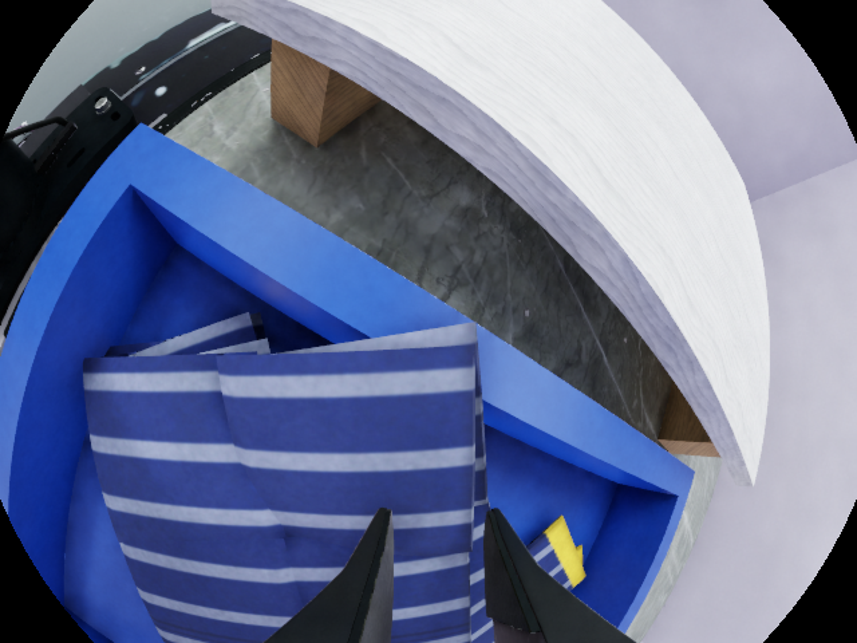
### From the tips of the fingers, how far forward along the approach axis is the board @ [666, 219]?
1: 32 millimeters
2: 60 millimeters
1

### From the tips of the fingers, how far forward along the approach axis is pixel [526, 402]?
30 millimeters

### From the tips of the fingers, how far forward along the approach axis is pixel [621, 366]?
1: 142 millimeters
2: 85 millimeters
1

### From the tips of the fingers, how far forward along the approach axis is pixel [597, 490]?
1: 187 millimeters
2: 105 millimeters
2

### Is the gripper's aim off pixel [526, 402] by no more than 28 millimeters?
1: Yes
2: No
2

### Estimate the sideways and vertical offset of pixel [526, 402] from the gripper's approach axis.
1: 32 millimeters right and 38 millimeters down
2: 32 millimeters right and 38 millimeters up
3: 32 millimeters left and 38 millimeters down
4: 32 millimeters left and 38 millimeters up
2

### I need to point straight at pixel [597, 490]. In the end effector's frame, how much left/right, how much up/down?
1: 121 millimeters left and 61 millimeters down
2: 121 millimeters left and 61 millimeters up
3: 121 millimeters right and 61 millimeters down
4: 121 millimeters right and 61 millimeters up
3

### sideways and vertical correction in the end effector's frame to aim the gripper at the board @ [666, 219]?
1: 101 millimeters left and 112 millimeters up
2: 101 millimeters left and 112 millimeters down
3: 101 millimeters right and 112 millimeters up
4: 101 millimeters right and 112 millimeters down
3

